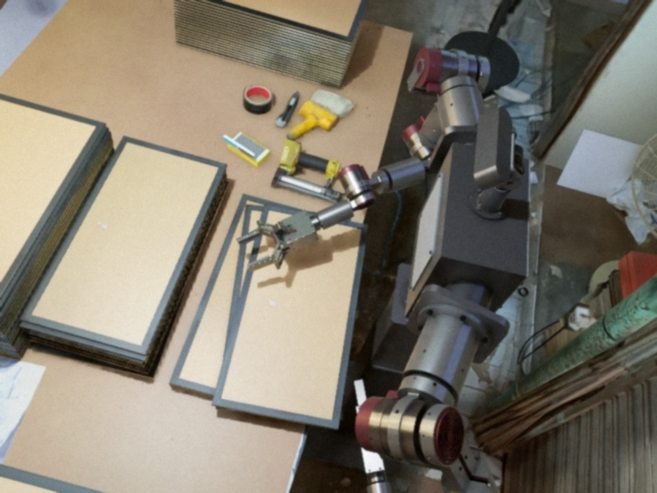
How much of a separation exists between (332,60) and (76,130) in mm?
838

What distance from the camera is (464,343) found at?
104.3cm

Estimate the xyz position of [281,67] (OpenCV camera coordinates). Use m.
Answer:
(-0.163, -0.615, 2.059)

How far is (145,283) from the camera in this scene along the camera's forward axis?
1.502 m

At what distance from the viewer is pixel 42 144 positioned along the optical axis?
155.7 cm

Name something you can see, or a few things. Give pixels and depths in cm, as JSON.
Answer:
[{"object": "yellow pneumatic nail gun", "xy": [286, 168], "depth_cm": 183.5}, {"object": "tan panel", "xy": [200, 378], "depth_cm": 148.6}, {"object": "yellow brush", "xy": [318, 109], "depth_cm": 199.2}]

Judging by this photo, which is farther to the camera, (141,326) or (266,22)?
(266,22)

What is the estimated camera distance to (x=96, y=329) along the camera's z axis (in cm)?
142.9

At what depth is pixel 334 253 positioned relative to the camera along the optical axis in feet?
5.526

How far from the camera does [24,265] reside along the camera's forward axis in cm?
139.1

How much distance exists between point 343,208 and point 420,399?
2.180 ft

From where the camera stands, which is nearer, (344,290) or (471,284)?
(471,284)

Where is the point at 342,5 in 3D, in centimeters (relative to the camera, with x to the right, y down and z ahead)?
(4.6, -79.3, 197.5)

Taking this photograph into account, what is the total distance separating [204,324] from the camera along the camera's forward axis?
5.107 ft

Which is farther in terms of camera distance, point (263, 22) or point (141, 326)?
point (263, 22)

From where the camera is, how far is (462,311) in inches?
41.45

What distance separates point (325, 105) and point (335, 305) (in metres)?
0.754

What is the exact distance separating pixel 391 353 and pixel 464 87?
0.734m
